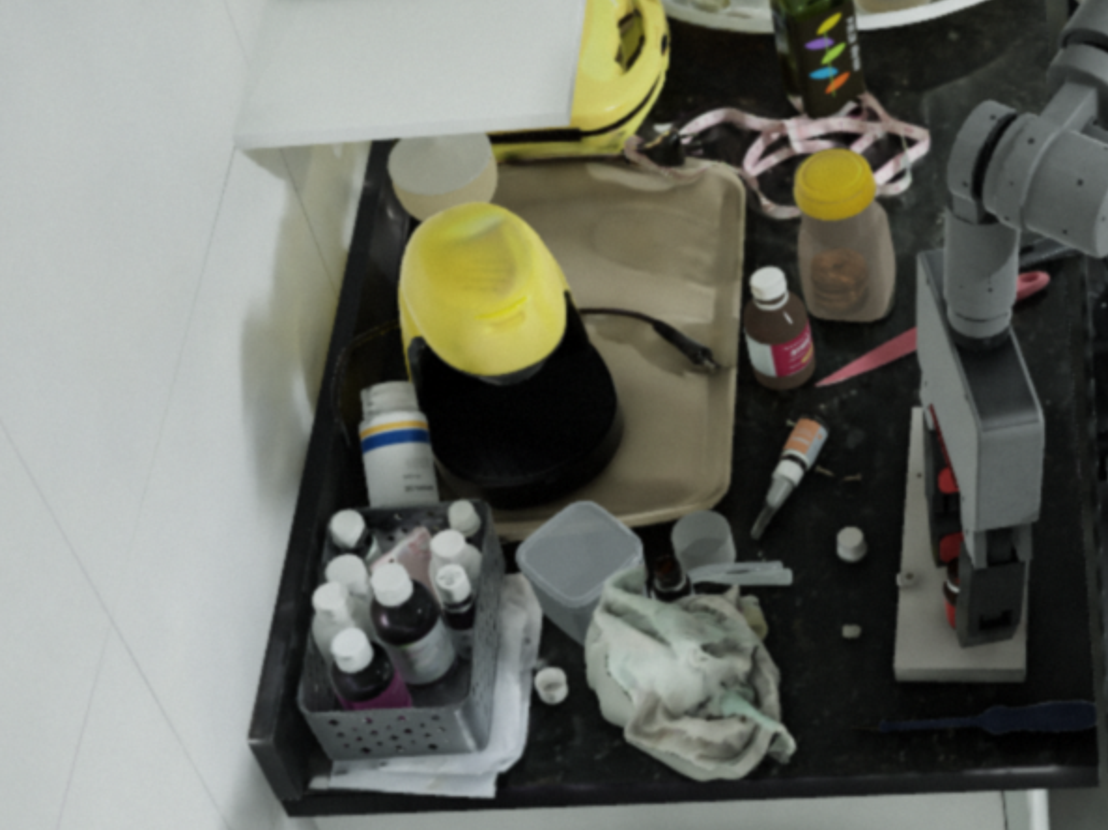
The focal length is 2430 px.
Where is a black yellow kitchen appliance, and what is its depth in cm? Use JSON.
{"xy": [488, 438], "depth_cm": 204.4}
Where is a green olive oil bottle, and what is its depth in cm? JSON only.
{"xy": [802, 19], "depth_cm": 219.9}
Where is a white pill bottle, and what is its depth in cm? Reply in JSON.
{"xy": [400, 468], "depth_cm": 199.8}
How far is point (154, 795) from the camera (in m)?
1.630
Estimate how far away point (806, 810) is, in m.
1.909
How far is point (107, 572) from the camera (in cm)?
157.3
